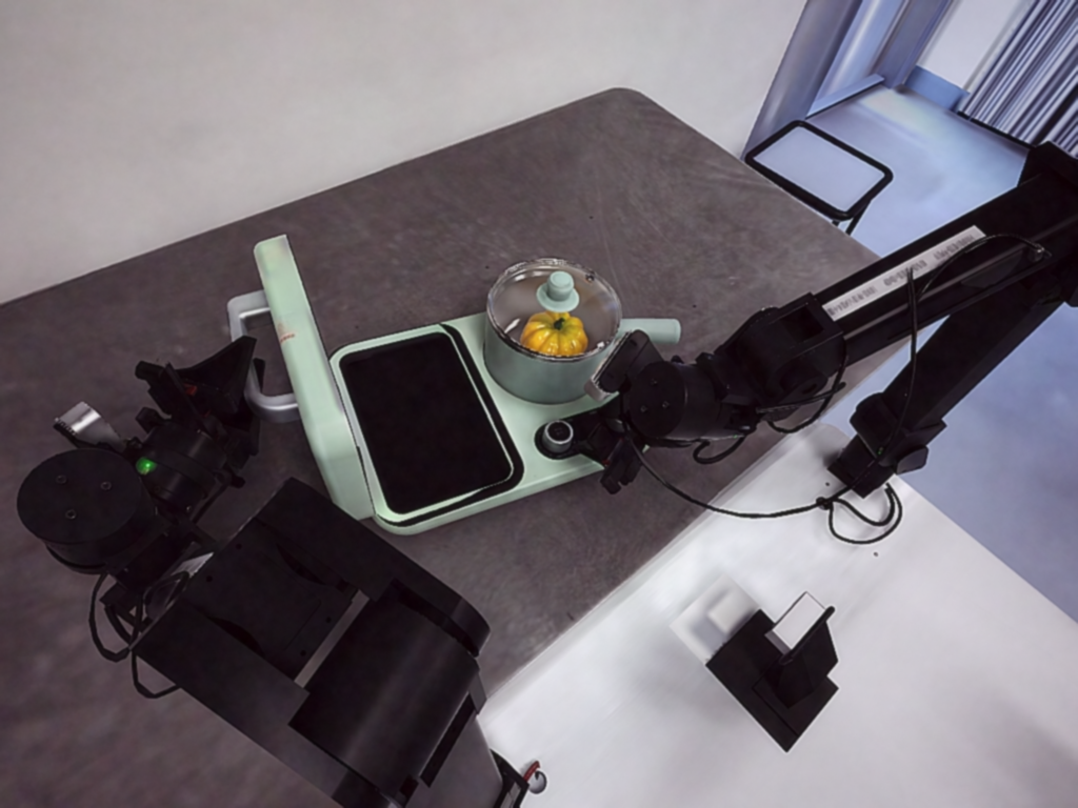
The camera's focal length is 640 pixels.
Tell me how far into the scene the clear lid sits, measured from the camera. 71.8 centimeters.
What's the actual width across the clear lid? 15.5 centimeters.
